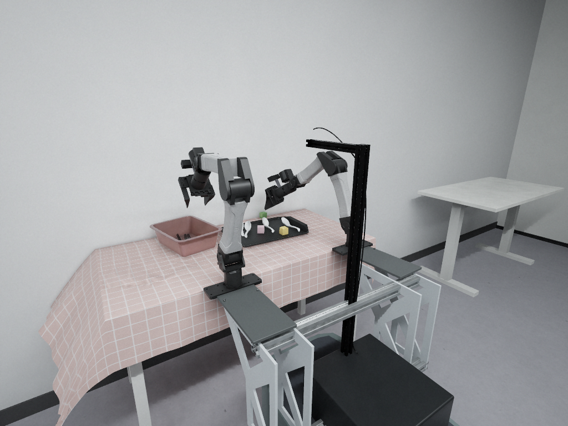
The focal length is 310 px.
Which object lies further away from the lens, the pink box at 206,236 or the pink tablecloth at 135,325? The pink box.
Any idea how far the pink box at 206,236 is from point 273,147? 0.70 metres.
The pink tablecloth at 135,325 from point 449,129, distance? 2.85 metres.
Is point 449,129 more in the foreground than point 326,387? No.
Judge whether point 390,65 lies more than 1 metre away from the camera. Yes.
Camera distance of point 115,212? 1.42 metres.
